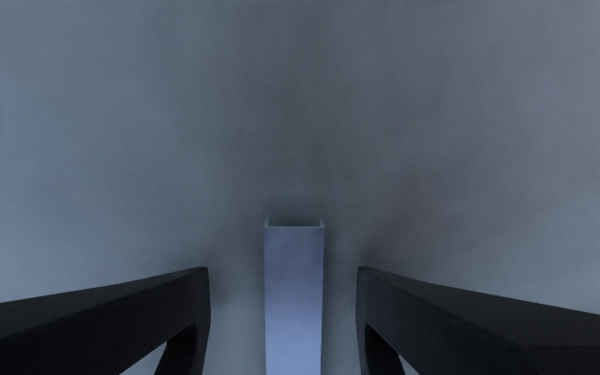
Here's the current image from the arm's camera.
Prompt: Say whether the spot at (x=330, y=356) is located less than 25 cm from the camera that shot this.
A. Yes B. No
Response: A.

Prompt: How far back from the lens is the spot at (x=201, y=262)?
A. 23.1 cm B. 16.2 cm C. 11.3 cm
Response: C.

Prompt: Compute the norm of the vector from the spot at (x=320, y=172) to the spot at (x=330, y=356).
A. 4.8 cm B. 8.5 cm C. 15.0 cm
Response: A.

Prompt: Compute the depth of the spot at (x=320, y=172) in camera coordinates.
A. 5.8 cm B. 3.2 cm C. 1.7 cm D. 10.6 cm
Response: D.

Prompt: Is the spot at (x=18, y=268) at less than 22 cm from the camera?
A. Yes B. No
Response: A.

